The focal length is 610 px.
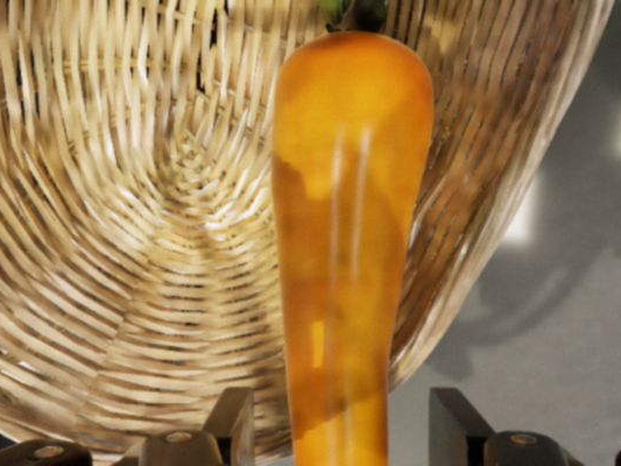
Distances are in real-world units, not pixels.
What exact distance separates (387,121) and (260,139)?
2.26 inches

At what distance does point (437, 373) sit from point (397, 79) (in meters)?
0.121

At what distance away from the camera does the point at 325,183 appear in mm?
131

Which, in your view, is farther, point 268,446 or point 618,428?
point 618,428

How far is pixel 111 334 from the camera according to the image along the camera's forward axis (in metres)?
0.177

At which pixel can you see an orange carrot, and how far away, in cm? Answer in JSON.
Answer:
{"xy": [354, 227], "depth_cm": 13.1}

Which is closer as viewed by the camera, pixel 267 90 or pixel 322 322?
pixel 322 322

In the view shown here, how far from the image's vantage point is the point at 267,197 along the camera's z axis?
0.615 feet

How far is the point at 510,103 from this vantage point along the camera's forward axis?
0.137m

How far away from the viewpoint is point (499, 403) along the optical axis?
22.0 centimetres

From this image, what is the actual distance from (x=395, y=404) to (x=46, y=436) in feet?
0.388

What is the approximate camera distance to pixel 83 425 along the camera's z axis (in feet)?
0.527

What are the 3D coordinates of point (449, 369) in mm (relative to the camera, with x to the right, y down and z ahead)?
(49, 48, 216)

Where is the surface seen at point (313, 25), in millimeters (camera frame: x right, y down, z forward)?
(1, -57, 169)

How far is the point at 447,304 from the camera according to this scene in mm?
139

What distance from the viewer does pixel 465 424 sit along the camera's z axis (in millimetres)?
111

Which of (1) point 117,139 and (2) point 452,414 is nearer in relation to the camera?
(2) point 452,414

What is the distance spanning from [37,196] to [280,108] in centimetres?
8.1
